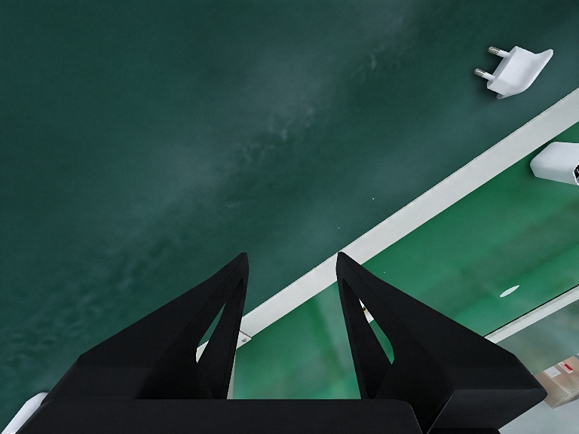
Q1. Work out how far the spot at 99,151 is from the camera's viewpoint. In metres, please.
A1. approximately 0.165 metres

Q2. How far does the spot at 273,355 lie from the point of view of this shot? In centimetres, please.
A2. approximately 34.0 centimetres

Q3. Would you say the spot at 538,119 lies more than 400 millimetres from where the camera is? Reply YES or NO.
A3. NO

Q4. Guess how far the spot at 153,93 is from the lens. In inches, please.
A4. approximately 6.1 inches

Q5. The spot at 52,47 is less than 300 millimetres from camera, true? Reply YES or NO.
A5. YES

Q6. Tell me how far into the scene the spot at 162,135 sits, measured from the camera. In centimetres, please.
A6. approximately 16.8 centimetres

